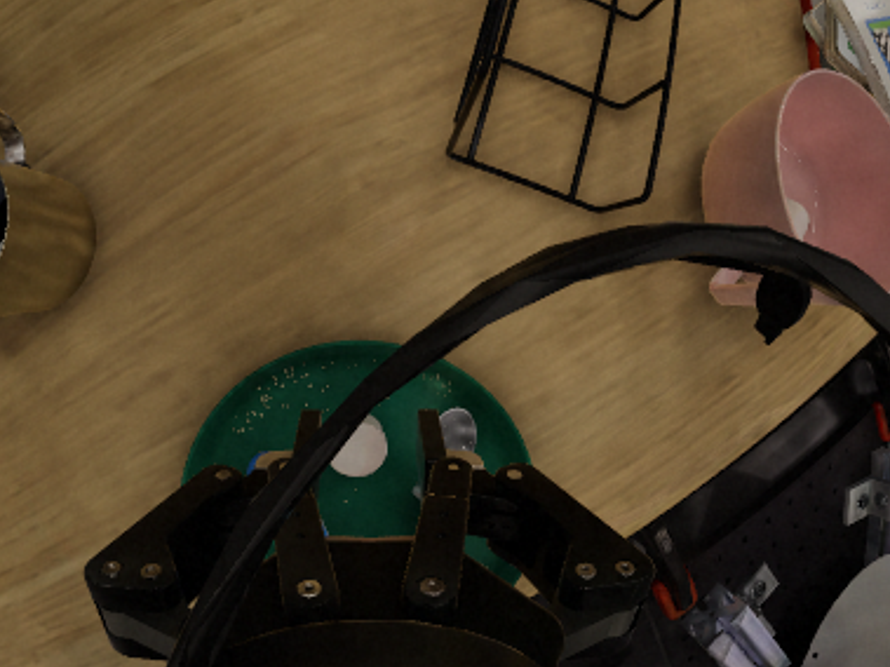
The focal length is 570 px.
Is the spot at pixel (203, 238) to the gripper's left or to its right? left
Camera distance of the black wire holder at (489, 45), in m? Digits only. 0.178
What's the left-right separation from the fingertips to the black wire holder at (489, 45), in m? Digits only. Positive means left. -0.042
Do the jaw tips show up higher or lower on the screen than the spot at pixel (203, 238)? lower
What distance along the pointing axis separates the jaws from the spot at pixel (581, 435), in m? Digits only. 0.079
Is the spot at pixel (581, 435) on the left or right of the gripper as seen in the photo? right
